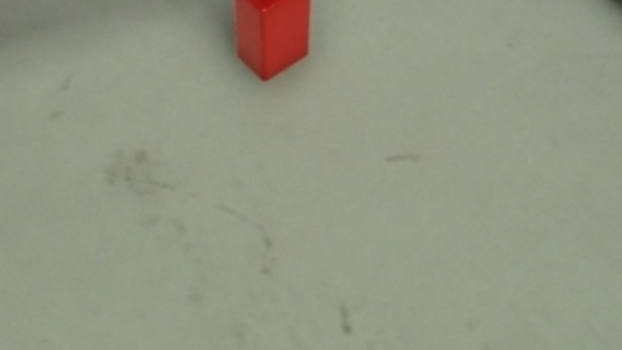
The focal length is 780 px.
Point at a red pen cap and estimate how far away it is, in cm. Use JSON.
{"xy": [264, 4], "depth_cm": 15.8}
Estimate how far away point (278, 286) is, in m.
0.146
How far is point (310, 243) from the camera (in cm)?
15.1
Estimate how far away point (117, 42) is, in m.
0.187
